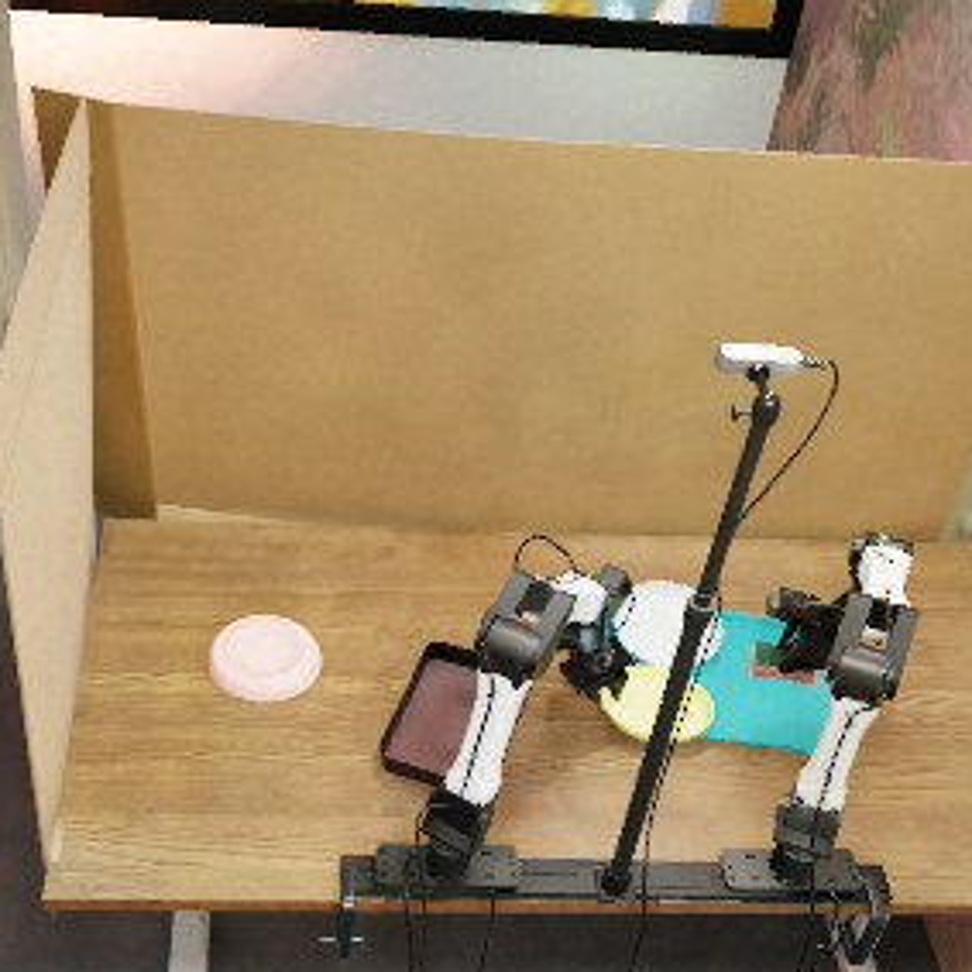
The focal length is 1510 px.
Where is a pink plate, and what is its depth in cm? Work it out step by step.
Location: (273, 668)
Edges: (206, 657), (321, 657)
Apparent span = 321 - 206 = 115 px
True span ≈ 18.5 cm
Distance from the camera = focal length · true span / apparent span = 1510 · 18.5 / 115 = 242.9 cm
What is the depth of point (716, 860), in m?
2.225
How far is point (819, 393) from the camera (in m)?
2.572
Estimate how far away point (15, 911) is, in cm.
289.8
